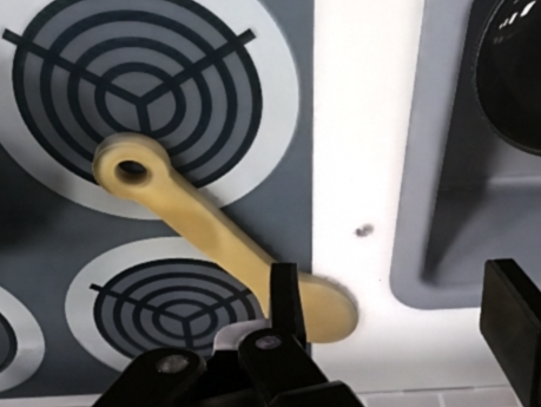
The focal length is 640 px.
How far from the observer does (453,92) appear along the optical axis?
24.0 centimetres

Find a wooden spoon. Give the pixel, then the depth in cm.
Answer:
(242, 257), 28.5 cm

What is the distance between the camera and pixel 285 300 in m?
0.143

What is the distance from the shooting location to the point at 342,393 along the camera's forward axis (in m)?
0.098

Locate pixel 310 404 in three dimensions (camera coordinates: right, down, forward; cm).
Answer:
(0.6, 3.0, 9.5)

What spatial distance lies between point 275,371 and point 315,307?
20.3 centimetres

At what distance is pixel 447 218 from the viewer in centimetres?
34.7

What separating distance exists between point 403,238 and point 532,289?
0.471 ft

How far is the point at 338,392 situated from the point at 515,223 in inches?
10.74

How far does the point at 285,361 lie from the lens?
4.47 inches

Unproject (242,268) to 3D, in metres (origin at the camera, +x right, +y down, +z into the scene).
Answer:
(-0.012, 0.030, 0.290)

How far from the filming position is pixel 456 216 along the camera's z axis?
0.348 meters

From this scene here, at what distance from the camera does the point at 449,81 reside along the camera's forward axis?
0.236 m

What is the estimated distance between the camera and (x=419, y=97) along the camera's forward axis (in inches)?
9.43
